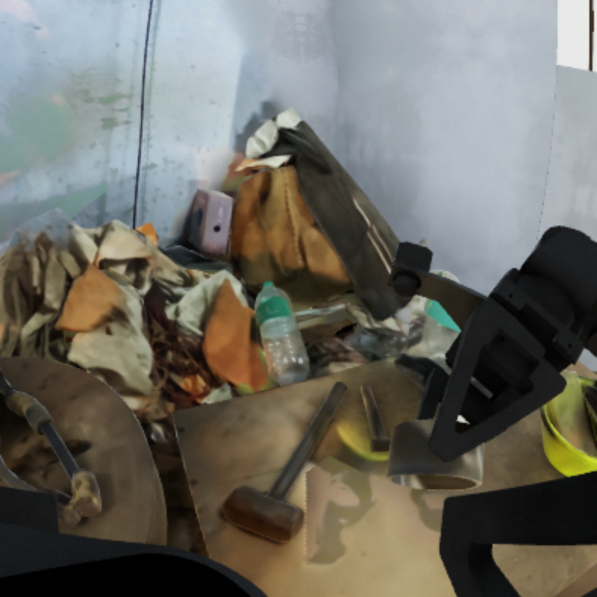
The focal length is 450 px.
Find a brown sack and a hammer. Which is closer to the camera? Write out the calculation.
Brown sack: pixel (291, 252), depth ~ 100.1 cm
Hammer: pixel (246, 511), depth ~ 49.6 cm
Comparison: 49.6 < 100.1
Answer: hammer
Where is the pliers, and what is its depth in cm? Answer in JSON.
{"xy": [41, 418], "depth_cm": 29.2}
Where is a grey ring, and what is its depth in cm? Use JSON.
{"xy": [417, 471], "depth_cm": 20.8}
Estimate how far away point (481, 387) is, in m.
0.703
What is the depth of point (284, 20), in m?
1.139
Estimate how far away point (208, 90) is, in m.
1.060
